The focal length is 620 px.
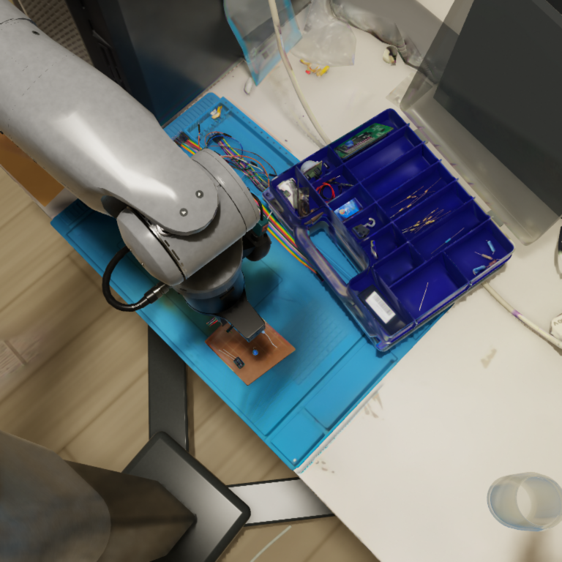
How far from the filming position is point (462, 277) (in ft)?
2.37

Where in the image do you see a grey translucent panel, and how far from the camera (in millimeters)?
(506,140), 731 millimeters

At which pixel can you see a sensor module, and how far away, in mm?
(314, 167), 770 mm

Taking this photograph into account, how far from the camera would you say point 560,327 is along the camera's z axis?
75.7 centimetres

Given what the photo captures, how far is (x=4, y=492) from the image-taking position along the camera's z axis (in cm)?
38.6

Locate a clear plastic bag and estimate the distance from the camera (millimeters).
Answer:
(317, 37), 910 millimeters

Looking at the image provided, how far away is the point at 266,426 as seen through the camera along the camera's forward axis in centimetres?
72.9

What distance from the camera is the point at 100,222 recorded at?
0.82 metres

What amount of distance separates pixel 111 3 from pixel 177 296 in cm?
34.4

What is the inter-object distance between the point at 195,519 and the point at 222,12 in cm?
99.8

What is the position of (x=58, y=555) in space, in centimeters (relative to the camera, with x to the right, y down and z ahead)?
(-15.6, 19.2, 43.2)

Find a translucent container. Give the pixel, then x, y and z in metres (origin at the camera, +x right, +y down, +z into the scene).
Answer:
[522, 512], at (0.270, 0.259, 0.689)

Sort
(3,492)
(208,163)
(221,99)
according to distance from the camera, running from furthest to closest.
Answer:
(221,99) > (208,163) > (3,492)

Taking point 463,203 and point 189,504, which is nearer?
point 463,203

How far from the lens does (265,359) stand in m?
0.75

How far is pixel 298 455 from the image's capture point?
0.72m

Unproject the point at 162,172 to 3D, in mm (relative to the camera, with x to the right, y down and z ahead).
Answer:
(-86, -80, 451)

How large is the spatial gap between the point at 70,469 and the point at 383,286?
1.297ft

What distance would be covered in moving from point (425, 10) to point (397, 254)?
1.347 ft

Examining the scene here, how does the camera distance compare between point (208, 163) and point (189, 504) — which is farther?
point (189, 504)

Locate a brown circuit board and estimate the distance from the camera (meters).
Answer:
[222,338], 0.763 meters

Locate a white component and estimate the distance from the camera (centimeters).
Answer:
(289, 186), 77.9 centimeters

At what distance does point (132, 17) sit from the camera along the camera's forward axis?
2.241 feet
